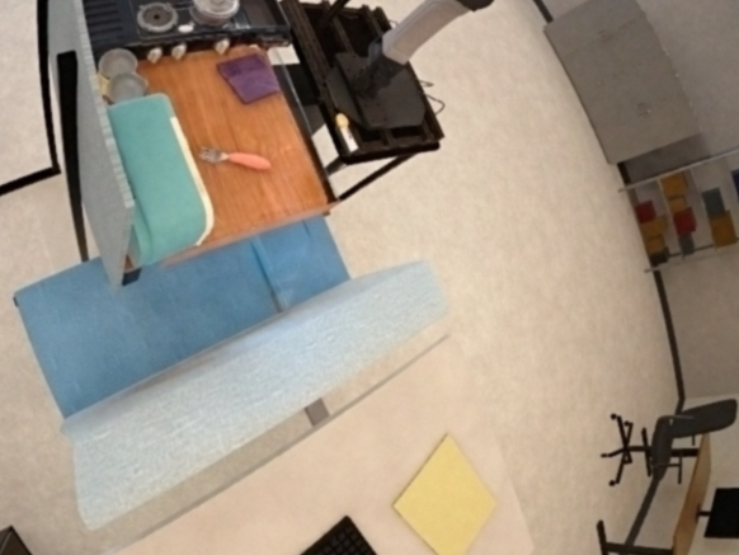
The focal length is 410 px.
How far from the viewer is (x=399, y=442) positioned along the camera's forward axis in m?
0.792

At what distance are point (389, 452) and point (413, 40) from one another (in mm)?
810

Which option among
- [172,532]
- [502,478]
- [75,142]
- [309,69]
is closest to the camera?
[75,142]

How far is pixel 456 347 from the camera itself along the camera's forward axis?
94.1 centimetres

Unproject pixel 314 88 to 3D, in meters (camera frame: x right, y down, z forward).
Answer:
(-0.129, -0.443, 0.893)

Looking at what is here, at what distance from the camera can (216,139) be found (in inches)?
26.67

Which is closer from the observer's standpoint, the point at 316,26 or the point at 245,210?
the point at 245,210

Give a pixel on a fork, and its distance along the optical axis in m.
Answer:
(250, 160), 0.692 m

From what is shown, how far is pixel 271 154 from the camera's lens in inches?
29.05

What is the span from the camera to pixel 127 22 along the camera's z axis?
1.835 ft

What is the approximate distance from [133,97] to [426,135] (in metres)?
0.723

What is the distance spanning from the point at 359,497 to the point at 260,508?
0.660 ft

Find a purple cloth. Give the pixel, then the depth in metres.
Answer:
(258,73), 0.738 metres

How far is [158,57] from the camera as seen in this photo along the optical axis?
2.038 feet

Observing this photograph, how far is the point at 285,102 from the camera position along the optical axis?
0.779 m

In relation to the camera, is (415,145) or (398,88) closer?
(398,88)

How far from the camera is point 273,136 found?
748 millimetres

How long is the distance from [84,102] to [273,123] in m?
0.455

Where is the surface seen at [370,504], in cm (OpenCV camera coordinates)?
(0.1, 44.2, 72.1)
